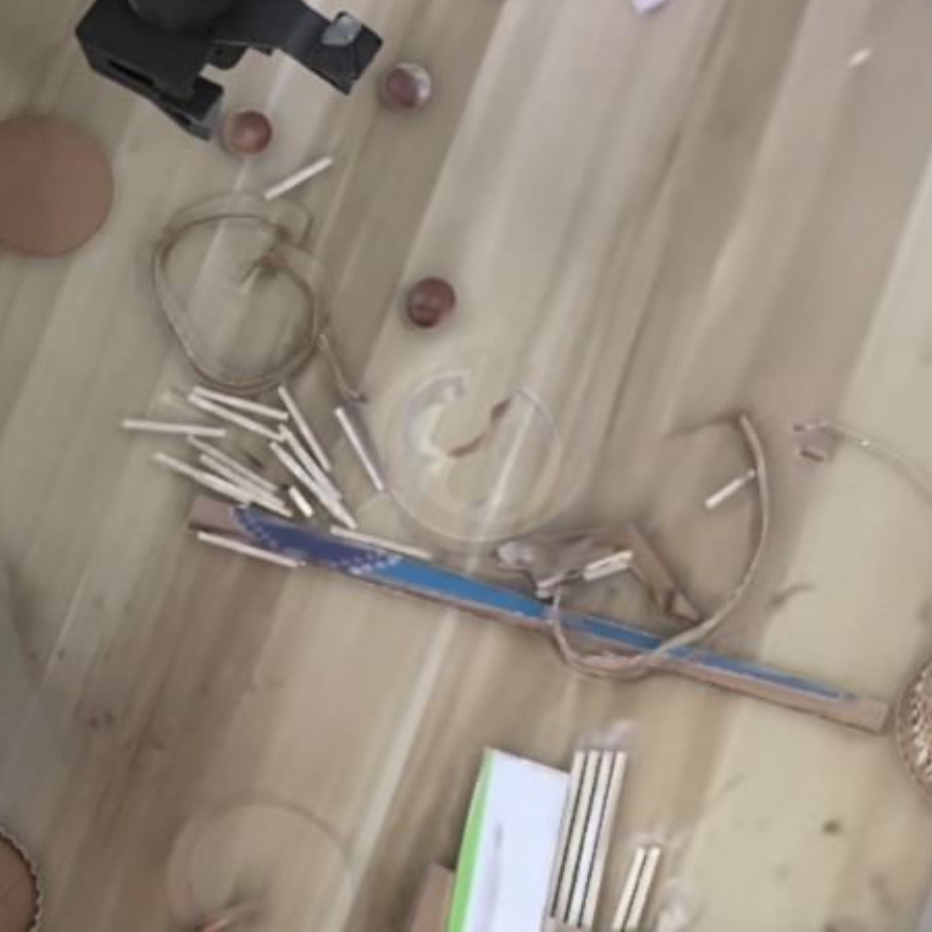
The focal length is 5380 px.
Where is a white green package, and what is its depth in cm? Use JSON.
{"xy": [509, 891], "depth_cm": 250.4}
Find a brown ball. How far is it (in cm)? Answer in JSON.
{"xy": [250, 131], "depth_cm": 263.0}
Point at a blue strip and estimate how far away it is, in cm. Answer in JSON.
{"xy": [206, 519], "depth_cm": 257.3}
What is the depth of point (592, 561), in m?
2.579
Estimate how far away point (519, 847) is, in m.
2.513
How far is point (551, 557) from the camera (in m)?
2.577
